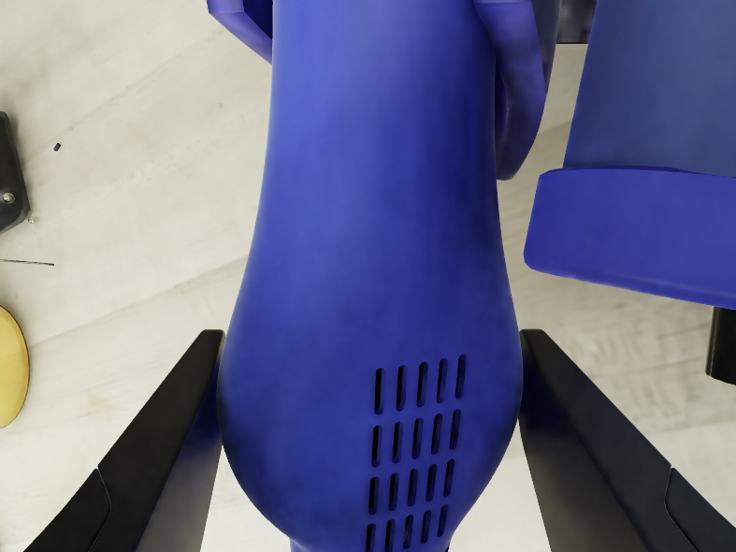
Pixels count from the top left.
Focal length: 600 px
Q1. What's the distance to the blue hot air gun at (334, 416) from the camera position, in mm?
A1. 89 millimetres.

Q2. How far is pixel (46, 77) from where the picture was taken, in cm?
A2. 28.5 centimetres.

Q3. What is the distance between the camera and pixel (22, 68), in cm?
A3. 29.3 centimetres.

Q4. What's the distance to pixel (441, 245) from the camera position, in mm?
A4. 85 millimetres.

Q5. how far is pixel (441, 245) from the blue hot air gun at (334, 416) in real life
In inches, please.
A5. 1.2 inches.

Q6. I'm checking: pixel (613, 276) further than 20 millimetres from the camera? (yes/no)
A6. Yes.

